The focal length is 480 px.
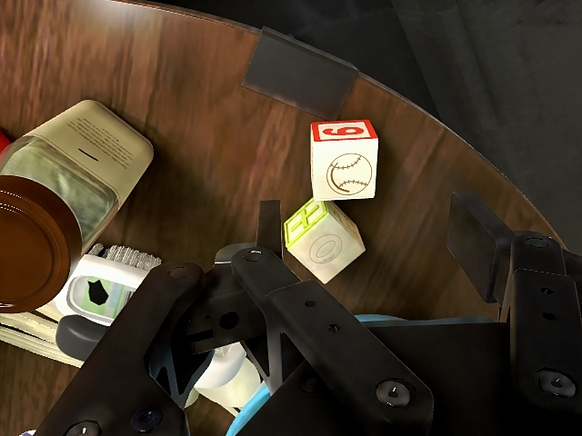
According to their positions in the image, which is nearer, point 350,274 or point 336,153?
point 336,153

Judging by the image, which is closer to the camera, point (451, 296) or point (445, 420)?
point (445, 420)

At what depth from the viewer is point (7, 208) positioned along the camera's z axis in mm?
143

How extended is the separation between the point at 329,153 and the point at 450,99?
928mm

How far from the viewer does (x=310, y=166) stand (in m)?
0.253

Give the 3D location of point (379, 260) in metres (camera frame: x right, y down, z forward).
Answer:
(0.051, 0.025, 0.279)

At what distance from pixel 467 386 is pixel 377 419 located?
0.074 feet

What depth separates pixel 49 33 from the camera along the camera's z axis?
0.723 feet

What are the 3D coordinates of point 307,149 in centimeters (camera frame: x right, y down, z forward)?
(0.9, -3.6, 24.9)

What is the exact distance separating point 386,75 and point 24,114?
1.112 m

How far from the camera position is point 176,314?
0.348ft

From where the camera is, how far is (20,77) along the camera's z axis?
229mm

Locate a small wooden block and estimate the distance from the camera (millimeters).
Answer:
(339, 173), 223 millimeters

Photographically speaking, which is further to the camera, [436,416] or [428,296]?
[428,296]

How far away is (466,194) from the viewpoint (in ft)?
0.529

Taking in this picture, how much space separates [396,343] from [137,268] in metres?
0.186

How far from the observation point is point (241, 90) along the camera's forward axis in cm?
23.5

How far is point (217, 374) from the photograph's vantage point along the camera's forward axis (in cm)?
22.9

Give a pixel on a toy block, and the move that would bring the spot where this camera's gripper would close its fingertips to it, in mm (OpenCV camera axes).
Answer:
[327,251], offset (-7, 18, 69)
